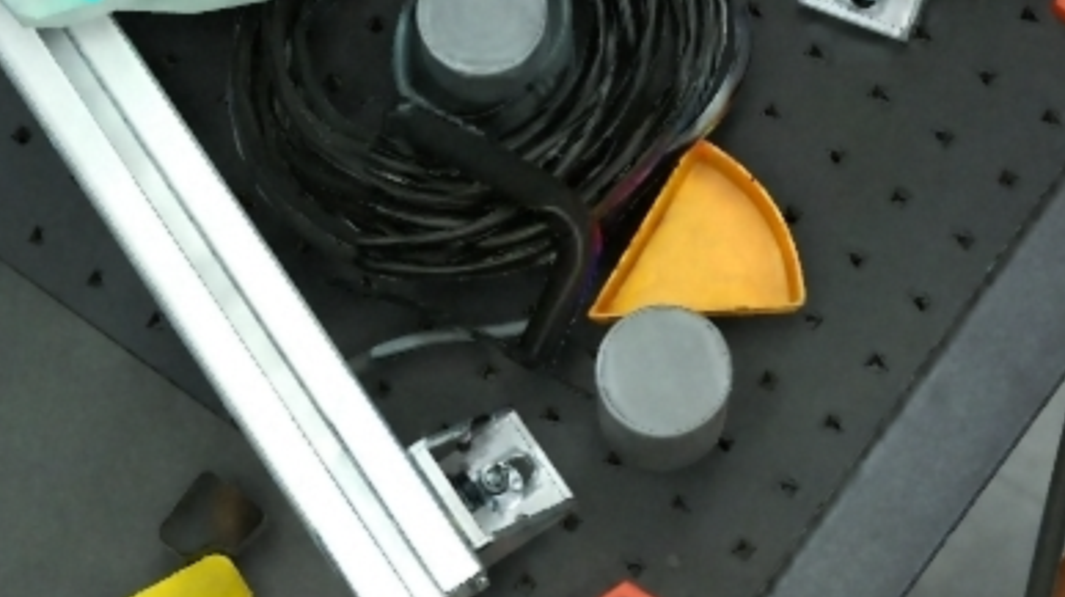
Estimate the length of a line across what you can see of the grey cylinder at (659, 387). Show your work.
Physical size ≈ 4.1 cm
Endpoints: (597, 387), (731, 387)
Size in pixels = 731 − 597 = 134 px
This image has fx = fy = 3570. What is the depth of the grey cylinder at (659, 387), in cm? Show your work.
Distance from the camera = focal length × physical size / size in pixels = 3570 × 4.1 / 134 = 109.2 cm
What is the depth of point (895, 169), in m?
1.19
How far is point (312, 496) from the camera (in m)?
1.14
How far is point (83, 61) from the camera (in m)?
1.20
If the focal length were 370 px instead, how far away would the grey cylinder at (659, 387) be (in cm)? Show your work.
Distance from the camera = focal length × physical size / size in pixels = 370 × 4.1 / 134 = 11.3 cm
